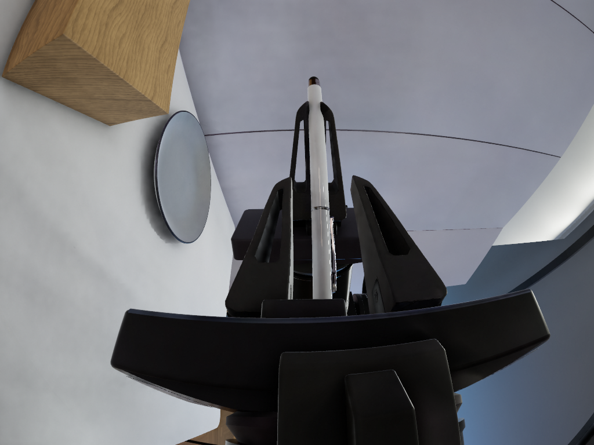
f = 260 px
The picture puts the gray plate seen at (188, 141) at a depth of 44cm.
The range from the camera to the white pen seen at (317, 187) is 13cm.
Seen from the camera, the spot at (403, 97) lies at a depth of 45cm.
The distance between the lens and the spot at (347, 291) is 19cm.
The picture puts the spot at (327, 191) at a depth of 13cm.
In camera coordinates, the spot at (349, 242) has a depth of 16cm.
